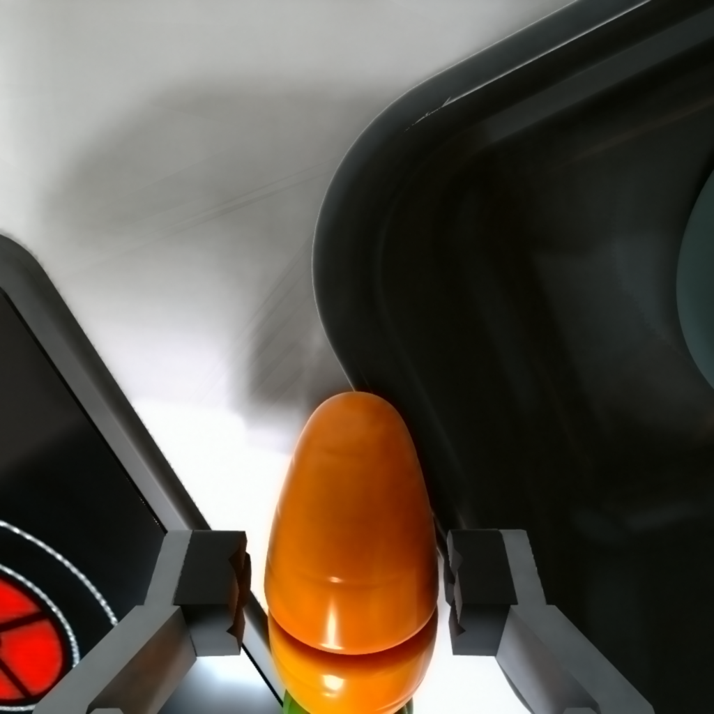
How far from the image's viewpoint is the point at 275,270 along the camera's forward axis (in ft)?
0.41

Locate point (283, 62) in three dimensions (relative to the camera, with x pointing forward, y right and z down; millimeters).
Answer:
(110, -13, -53)

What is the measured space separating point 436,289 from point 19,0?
0.11 meters

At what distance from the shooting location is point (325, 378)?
13.3 cm

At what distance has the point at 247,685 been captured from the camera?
168 millimetres

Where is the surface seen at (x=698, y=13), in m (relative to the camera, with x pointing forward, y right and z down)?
(0.099, 0.056, -0.056)

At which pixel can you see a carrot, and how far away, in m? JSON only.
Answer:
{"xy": [382, 578], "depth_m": 0.110}

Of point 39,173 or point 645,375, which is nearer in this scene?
point 39,173

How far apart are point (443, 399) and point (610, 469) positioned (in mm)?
93

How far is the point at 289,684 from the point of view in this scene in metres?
0.12

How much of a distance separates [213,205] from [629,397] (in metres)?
0.14

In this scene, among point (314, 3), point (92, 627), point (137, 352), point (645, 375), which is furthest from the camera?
point (645, 375)

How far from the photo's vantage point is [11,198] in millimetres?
126

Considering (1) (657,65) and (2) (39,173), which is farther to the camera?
(1) (657,65)

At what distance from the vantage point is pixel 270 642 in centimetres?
12.9

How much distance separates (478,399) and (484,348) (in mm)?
22

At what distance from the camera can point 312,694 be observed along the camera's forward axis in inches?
4.74

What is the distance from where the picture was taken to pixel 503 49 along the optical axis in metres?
0.10
